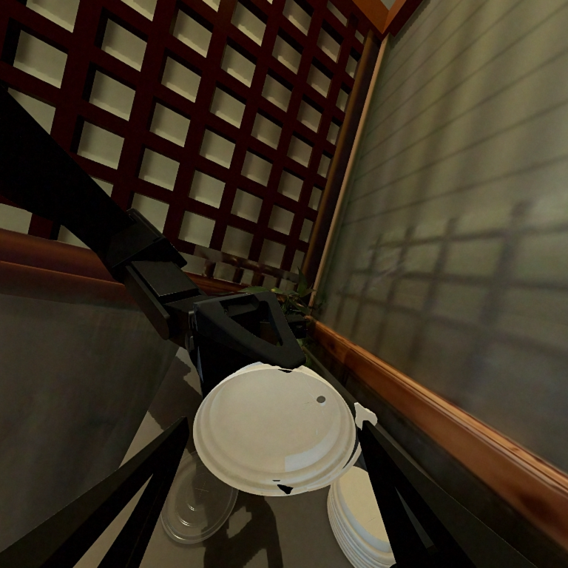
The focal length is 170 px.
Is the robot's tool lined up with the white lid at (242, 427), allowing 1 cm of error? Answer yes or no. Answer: No.
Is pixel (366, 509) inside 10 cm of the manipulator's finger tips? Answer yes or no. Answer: No.
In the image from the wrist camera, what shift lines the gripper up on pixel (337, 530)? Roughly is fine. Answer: 7 cm right, then 25 cm down.
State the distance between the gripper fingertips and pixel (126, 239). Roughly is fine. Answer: 37 cm.
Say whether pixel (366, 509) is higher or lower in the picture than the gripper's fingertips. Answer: Lower.
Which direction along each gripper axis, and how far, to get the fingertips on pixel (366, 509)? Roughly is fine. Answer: 11 cm right, then 23 cm down, then 7 cm forward.
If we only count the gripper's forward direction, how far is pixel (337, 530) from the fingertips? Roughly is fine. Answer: 6 cm.
